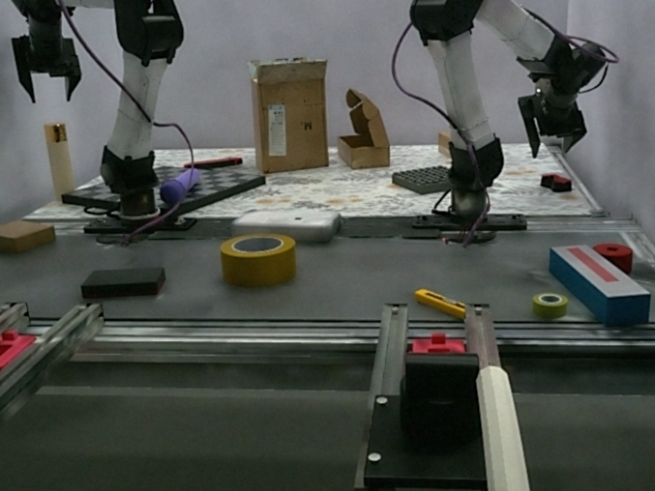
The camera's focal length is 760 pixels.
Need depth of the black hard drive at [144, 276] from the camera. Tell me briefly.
1.11 m.
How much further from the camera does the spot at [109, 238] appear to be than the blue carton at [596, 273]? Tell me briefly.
By about 0.42 m.
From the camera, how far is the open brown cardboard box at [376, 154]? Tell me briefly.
Depth: 1.81 m.
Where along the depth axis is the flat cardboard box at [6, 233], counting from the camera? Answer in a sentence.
That's 1.34 m.
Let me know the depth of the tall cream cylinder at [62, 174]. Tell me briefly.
Depth: 1.63 m.
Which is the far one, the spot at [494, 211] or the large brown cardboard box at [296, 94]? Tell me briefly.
The large brown cardboard box at [296, 94], I'd say.
